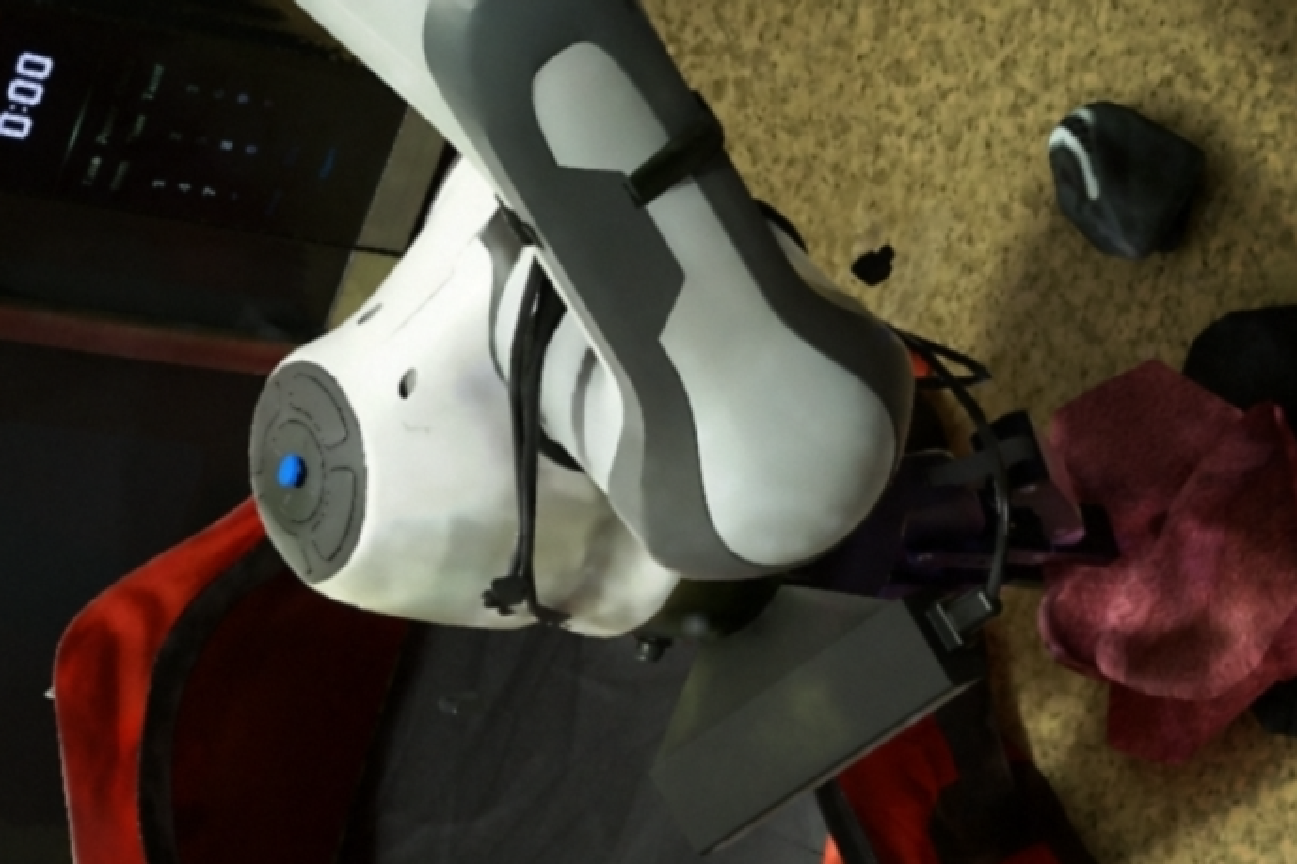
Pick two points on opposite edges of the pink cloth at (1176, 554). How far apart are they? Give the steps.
True size ≈ 13.0 cm
Endpoints: (1093, 387), (1251, 703)
Apparent size = sqrt((1251 - 1093)^2 + (703 - 387)^2) = 353 px
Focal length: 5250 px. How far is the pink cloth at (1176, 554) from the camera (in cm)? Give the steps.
Depth = focal length * true size / apparent size = 5250 * 13.0 / 353 = 193.3 cm
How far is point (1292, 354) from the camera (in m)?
1.915
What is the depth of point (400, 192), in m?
2.236
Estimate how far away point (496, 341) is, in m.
1.626
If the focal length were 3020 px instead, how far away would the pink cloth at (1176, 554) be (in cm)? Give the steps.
Depth = focal length * true size / apparent size = 3020 * 13.0 / 353 = 111.2 cm
